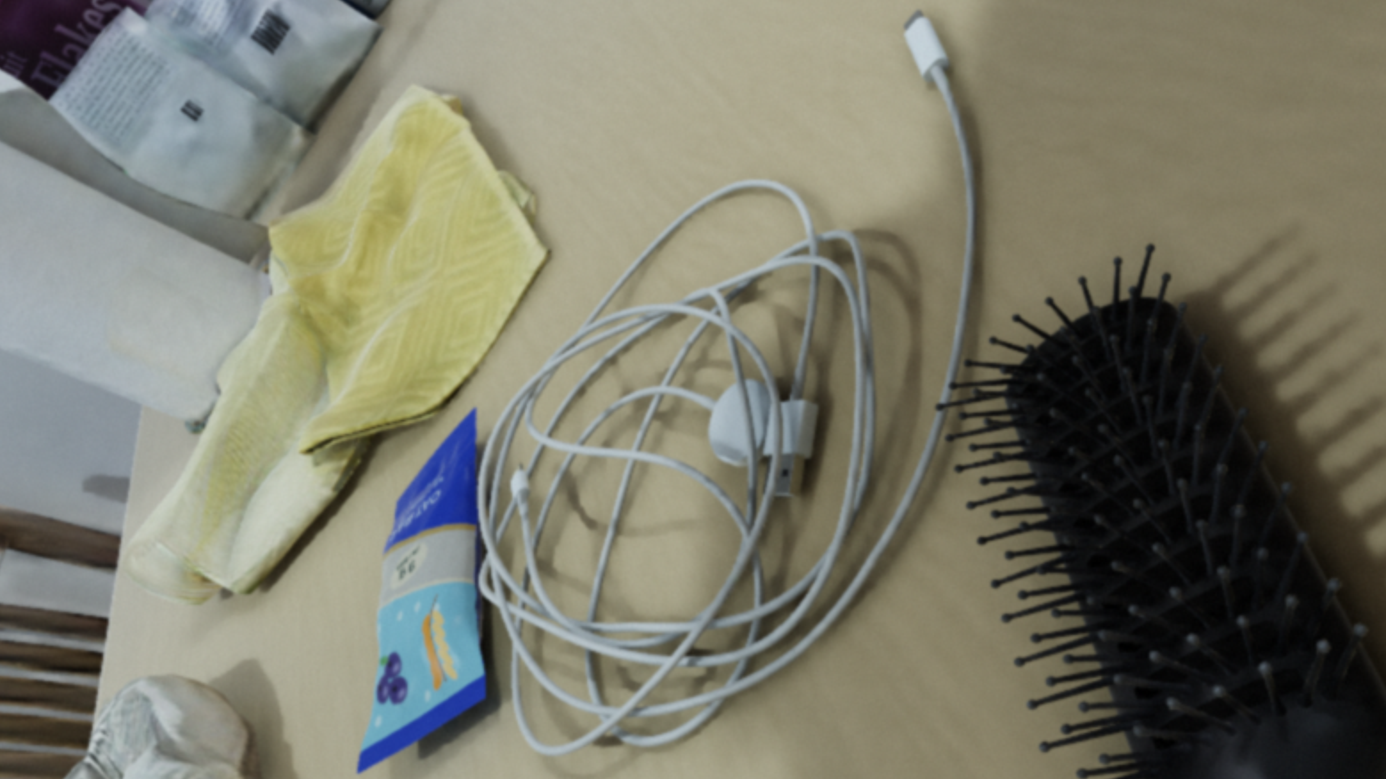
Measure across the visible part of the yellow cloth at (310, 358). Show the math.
True size: about 29.0 cm
Edges: (153, 510), (506, 170)
Size in the image = sqrt((506 - 153)^2 + (510 - 170)^2) = 490 px
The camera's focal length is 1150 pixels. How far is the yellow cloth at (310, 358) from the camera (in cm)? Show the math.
Depth = focal length * true size / size in the image = 1150 * 29.0 / 490 = 68.1 cm
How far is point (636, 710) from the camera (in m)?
0.33
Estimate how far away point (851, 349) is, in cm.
35.1
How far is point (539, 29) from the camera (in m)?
0.72
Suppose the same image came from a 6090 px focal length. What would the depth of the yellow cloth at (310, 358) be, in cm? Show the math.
Depth = focal length * true size / size in the image = 6090 * 29.0 / 490 = 360.4 cm
